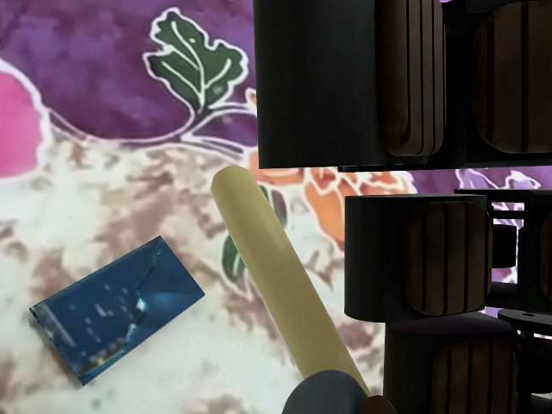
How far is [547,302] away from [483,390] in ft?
0.064

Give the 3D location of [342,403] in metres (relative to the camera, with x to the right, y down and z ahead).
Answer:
(0.009, 0.028, 0.073)

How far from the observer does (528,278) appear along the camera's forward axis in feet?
0.293

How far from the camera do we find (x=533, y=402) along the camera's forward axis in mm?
109

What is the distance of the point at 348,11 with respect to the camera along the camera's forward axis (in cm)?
4.3

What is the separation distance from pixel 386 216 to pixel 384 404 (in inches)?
1.06

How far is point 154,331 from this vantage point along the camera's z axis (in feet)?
0.584

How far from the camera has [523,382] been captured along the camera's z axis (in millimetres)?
102

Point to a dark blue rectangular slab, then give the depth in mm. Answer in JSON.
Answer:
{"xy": [111, 328], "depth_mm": 173}

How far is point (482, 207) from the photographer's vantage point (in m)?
0.084

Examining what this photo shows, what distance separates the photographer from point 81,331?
0.555 feet

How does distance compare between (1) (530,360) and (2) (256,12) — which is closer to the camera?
(2) (256,12)

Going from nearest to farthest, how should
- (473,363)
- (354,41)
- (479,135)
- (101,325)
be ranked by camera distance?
(354,41)
(479,135)
(473,363)
(101,325)

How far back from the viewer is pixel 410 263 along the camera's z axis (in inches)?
3.12

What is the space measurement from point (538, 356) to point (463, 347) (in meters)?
0.021

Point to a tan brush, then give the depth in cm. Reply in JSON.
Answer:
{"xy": [274, 283], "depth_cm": 9.7}

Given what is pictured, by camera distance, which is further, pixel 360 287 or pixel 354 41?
pixel 360 287

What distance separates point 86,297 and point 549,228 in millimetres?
145

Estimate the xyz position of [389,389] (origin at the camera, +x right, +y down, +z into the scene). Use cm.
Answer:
(2.1, 3.4, 9.6)
